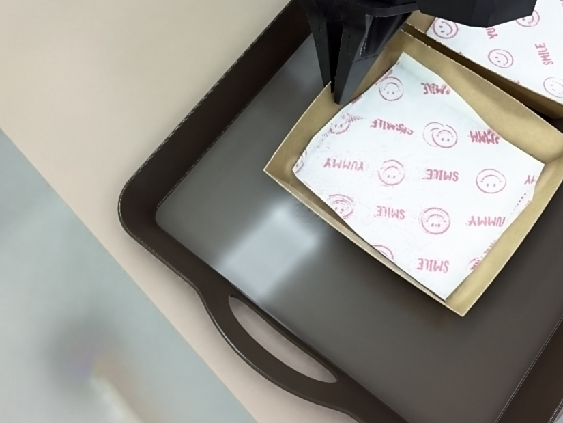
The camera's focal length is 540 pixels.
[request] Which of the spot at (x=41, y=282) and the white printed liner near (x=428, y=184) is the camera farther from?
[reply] The spot at (x=41, y=282)
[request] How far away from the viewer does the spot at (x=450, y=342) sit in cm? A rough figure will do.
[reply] 33 cm
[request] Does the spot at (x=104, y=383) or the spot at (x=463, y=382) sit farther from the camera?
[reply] The spot at (x=104, y=383)
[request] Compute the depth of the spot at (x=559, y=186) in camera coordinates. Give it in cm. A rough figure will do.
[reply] 35 cm
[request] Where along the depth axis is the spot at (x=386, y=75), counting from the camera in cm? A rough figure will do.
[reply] 37 cm
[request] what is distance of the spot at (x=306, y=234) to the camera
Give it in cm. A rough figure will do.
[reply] 36 cm
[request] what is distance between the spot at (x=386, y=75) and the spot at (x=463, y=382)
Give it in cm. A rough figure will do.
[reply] 20 cm
